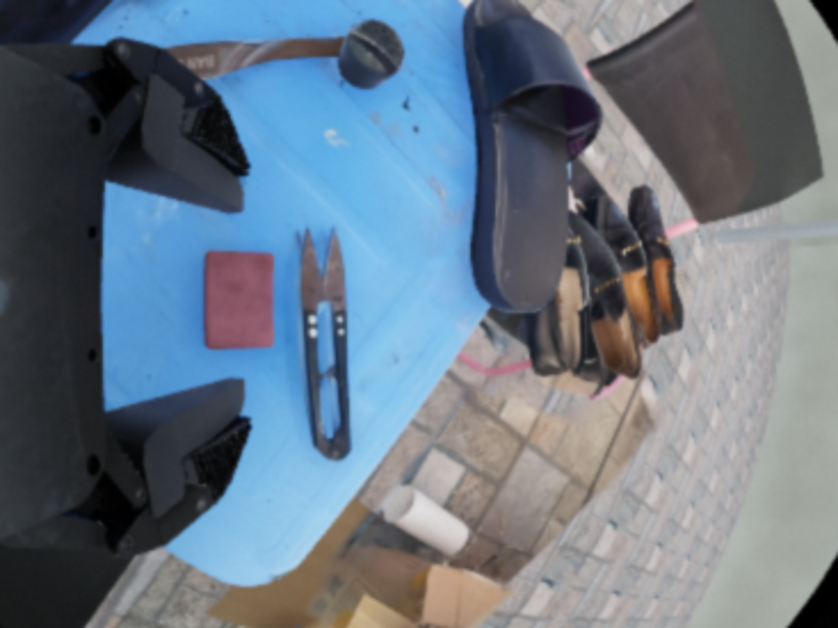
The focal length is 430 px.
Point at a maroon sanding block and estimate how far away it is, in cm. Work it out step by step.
Position in the image: (236, 320)
Endpoints: (238, 251), (238, 349)
Size in the image = 349 - 251 = 98 px
Real size ≈ 5.2 cm
Distance = focal length * real size / size in the image = 430 * 5.2 / 98 = 22.8 cm
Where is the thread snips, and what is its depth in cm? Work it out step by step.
Position in the image: (323, 293)
Endpoints: (319, 262), (328, 461)
Size in the image = sqrt((328 - 319)^2 + (461 - 262)^2) = 199 px
Real size ≈ 12.0 cm
Distance = focal length * real size / size in the image = 430 * 12.0 / 199 = 25.9 cm
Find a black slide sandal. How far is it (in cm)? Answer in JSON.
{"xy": [565, 115], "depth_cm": 33.3}
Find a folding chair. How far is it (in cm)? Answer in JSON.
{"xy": [736, 113], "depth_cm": 47.3}
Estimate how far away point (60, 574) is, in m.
0.330
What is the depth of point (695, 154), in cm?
56.9
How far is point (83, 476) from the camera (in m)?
0.063
